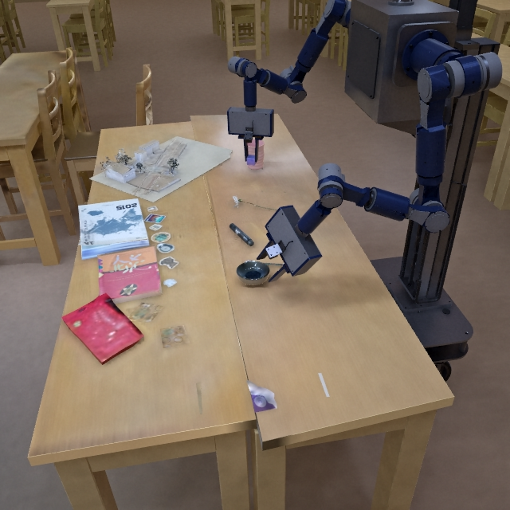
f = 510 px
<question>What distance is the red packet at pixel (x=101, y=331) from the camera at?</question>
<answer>1.26 m</answer>
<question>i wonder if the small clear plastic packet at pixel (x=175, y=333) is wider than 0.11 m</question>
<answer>no</answer>
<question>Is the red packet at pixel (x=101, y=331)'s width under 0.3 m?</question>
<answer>yes</answer>
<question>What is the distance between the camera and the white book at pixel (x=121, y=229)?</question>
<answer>1.62 m</answer>
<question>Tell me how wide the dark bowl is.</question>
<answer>0.09 m</answer>
